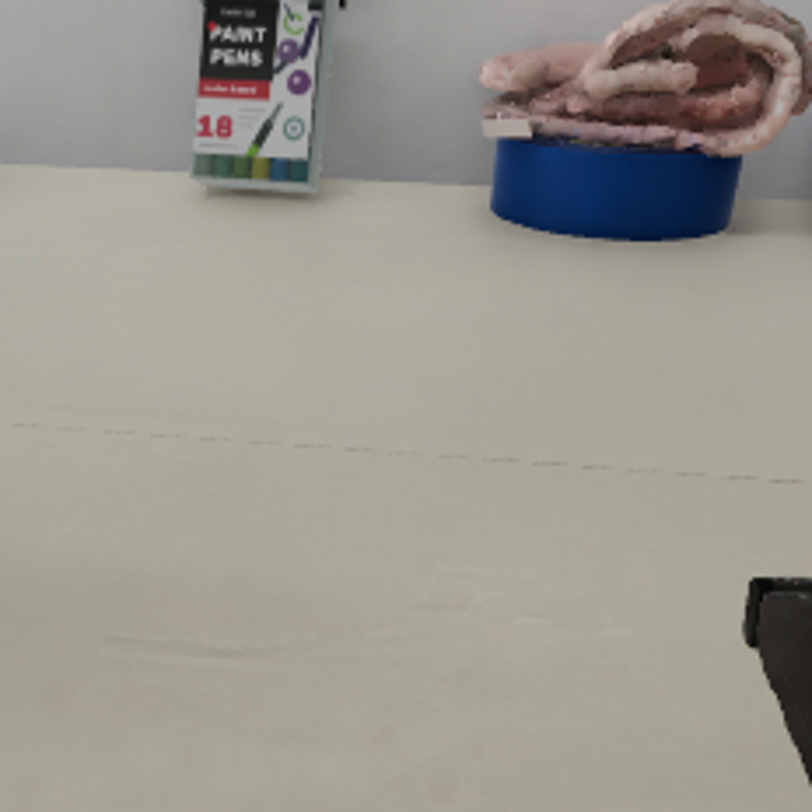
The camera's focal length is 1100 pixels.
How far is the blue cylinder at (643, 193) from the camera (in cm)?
52.3
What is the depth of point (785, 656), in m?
0.081
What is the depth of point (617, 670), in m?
0.211
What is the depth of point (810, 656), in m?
0.077
